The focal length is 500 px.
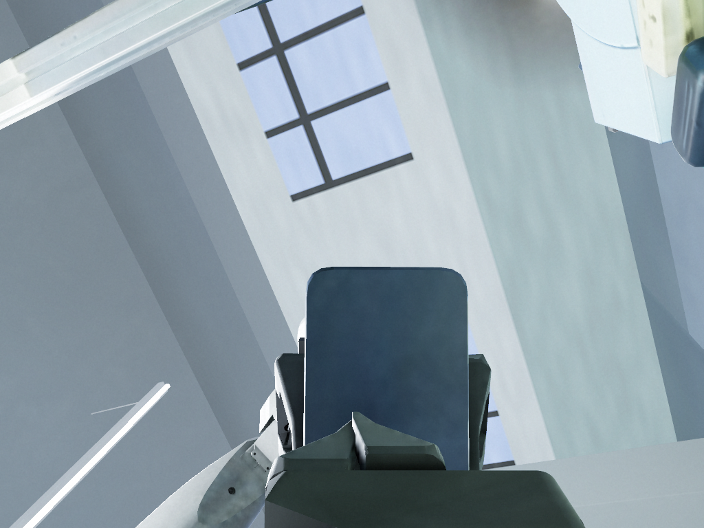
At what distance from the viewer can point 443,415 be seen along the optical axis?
0.225 metres

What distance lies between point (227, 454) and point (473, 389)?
59.1cm

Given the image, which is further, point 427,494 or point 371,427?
point 371,427

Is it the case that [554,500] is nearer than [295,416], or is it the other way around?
[554,500]

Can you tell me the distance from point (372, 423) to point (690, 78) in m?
0.377

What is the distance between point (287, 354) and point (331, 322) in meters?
0.065

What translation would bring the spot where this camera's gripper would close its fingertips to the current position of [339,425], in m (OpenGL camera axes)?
(-0.007, -0.006, -0.026)

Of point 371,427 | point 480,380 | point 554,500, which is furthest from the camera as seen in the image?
point 480,380

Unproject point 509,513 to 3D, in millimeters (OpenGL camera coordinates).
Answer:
(34, -54, -107)

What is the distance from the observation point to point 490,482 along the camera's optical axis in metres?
0.118

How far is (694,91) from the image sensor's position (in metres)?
0.374

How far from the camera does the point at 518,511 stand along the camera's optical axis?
0.108 m

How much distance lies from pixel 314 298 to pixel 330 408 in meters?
0.051

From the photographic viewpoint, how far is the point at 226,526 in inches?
26.09

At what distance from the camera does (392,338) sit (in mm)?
227

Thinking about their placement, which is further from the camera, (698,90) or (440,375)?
(698,90)

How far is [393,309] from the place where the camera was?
22.8cm

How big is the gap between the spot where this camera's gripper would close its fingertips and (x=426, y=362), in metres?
0.048

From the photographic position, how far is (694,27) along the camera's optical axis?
1.267 ft

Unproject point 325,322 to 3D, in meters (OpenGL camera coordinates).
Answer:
(-0.012, -0.027, -0.228)

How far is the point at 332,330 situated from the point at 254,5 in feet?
1.286

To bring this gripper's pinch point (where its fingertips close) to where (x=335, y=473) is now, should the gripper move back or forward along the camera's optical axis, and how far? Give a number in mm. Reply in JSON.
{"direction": "back", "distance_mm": 80}

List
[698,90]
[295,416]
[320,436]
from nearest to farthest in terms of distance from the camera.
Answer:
1. [320,436]
2. [295,416]
3. [698,90]

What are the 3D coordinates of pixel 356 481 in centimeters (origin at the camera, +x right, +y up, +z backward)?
(0.1, -5.2, -11.8)

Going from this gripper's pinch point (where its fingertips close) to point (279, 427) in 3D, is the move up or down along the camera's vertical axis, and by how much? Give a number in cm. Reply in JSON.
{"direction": "down", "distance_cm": 3.0}

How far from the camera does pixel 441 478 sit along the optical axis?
11.9 cm
